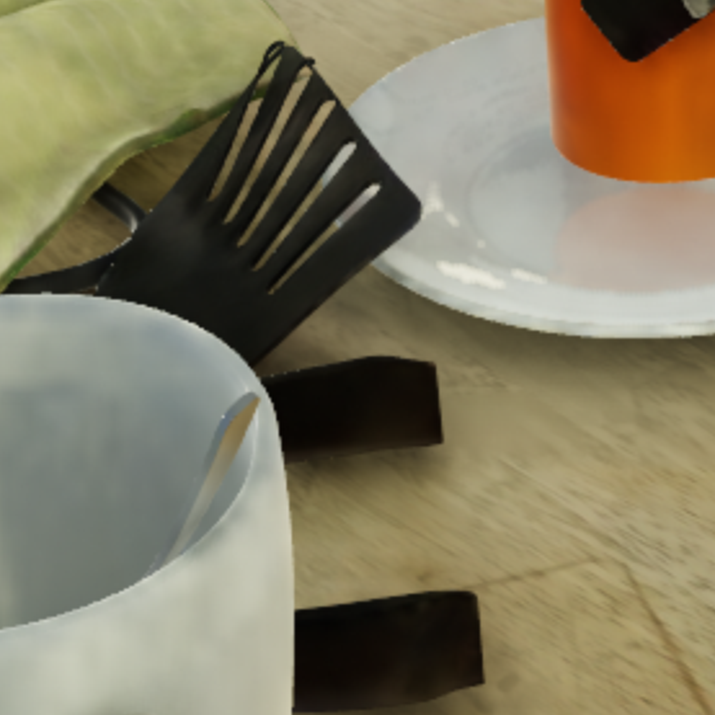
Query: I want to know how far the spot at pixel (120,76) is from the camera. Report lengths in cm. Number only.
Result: 64.2
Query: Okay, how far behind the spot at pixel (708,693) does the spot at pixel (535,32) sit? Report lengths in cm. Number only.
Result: 21.3
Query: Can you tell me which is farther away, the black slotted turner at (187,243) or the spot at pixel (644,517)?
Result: black slotted turner at (187,243)
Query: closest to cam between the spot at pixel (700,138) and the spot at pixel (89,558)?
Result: spot at pixel (89,558)
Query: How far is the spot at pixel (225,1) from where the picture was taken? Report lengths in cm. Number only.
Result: 66.5
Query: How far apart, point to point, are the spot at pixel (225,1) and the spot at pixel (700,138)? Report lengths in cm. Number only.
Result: 15.8
